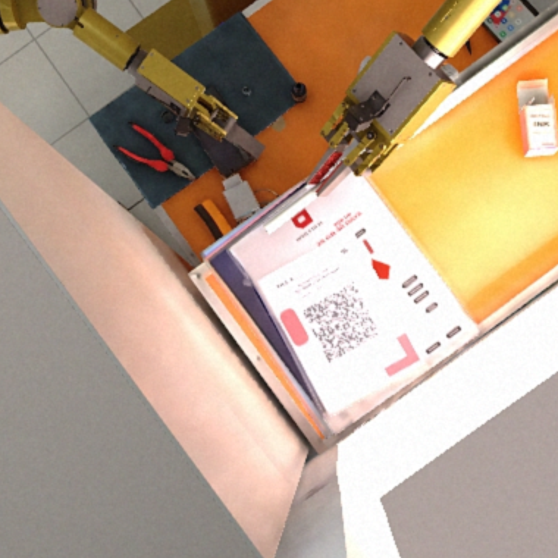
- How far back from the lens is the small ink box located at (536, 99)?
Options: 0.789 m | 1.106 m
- 1.106 m
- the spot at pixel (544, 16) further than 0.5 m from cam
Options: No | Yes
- Yes
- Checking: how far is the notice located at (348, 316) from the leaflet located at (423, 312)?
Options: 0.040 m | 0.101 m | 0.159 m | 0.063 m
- 0.101 m
